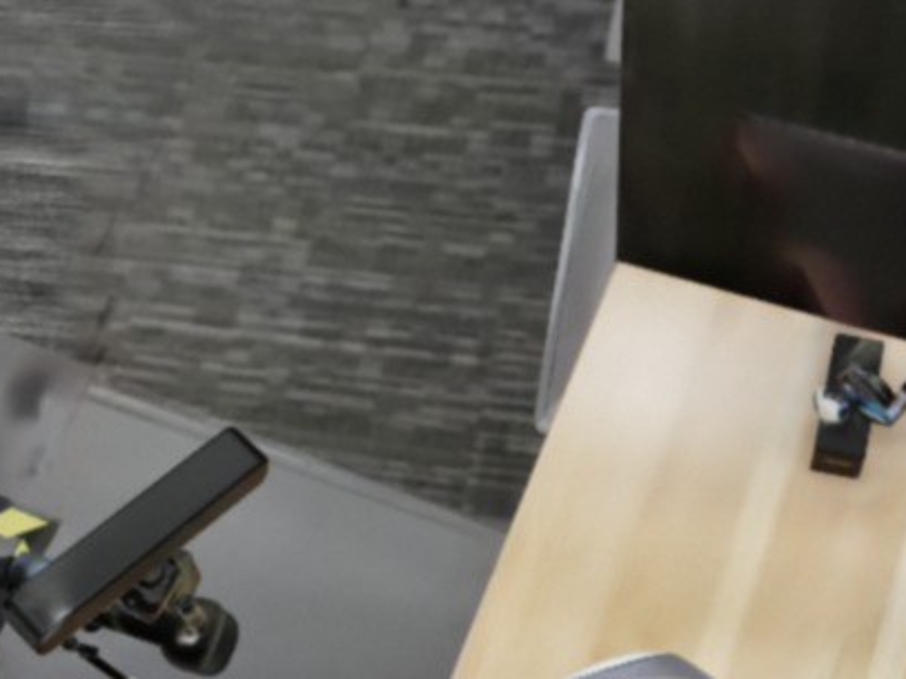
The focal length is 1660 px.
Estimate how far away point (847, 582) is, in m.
1.357
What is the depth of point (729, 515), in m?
1.397
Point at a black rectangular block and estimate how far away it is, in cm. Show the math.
Pixel: (849, 368)
Edge pixels: (834, 475), (883, 343)
Size in the image = sqrt((883 - 834)**2 + (475 - 343)**2) = 141 px
True size ~ 12.2 cm
Depth = focal length * true size / size in the image = 1660 * 12.2 / 141 = 143.6 cm
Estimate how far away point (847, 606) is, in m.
1.346
